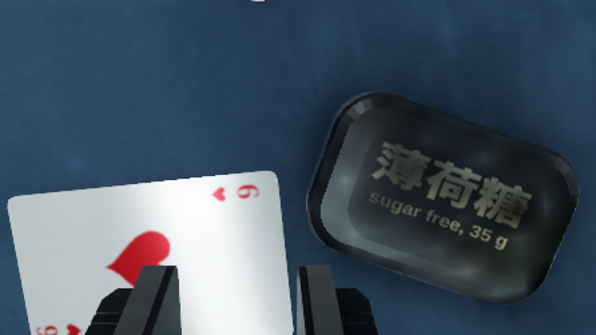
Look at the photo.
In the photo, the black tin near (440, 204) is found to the right of the gripper.
